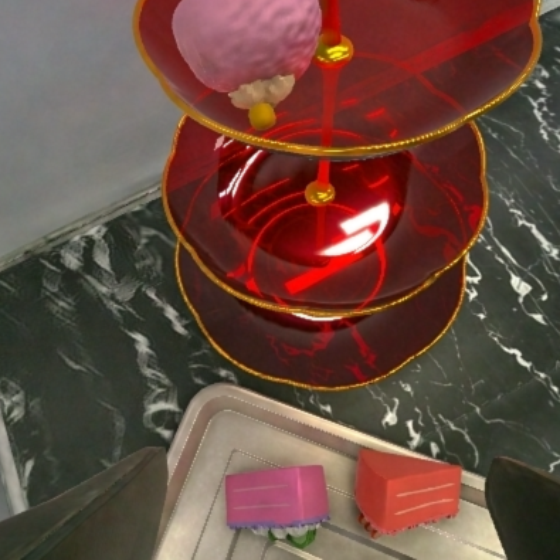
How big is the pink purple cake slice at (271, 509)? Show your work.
Real size ≈ 7.2 cm
Opposite edges: (227, 513), (328, 504)
Apparent size = √((328 − 227)² + (513 − 504)²) = 101 px
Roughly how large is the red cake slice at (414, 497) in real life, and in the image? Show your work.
Real size ≈ 7.1 cm
Opposite edges: (354, 493), (459, 501)
Apparent size = √((459 − 354)² + (501 − 493)²) = 105 px
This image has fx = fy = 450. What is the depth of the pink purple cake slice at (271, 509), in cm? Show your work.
Distance = focal length × real size / apparent size = 450 × 7.2 / 101 = 32.1 cm
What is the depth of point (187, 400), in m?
0.353
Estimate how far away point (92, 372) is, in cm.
36.7
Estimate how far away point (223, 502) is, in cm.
31.8
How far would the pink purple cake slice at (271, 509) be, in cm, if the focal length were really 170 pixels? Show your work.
Distance = focal length × real size / apparent size = 170 × 7.2 / 101 = 12.1 cm
